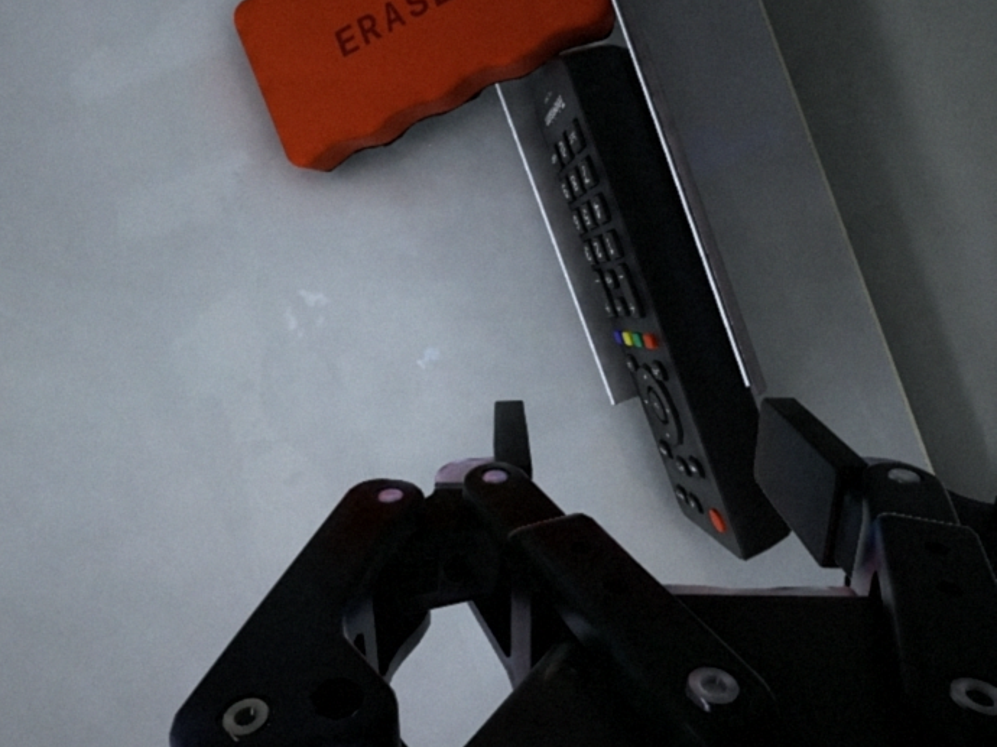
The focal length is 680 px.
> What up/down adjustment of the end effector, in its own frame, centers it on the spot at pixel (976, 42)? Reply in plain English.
Shift 0.102 m up.
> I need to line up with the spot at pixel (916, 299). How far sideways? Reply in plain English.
It's 0.141 m right.
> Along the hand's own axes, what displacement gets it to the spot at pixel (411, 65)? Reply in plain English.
Shift 0.061 m left, 0.088 m up and 0.066 m forward.
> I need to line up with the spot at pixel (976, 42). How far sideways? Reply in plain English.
It's 0.159 m right.
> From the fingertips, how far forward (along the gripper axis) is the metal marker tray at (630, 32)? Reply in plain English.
It's 0.049 m.
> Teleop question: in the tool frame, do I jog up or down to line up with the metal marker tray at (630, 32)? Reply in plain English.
Move the gripper up.
